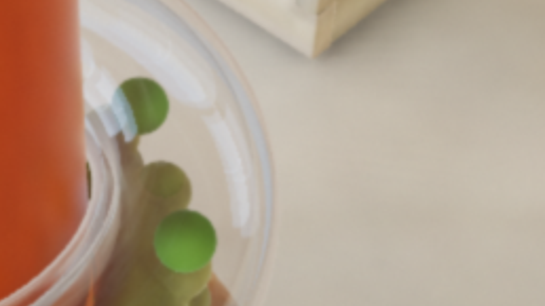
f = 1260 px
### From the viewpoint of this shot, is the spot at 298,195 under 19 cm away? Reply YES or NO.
NO

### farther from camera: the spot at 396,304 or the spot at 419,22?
the spot at 419,22

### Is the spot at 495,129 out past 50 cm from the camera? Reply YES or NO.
NO

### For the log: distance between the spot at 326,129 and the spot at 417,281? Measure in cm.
5.4 cm

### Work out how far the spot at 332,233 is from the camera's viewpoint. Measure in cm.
31.9 cm

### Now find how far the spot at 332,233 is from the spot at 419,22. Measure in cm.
8.7 cm

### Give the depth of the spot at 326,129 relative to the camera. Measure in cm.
34.3 cm

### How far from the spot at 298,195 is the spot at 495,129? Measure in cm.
6.1 cm

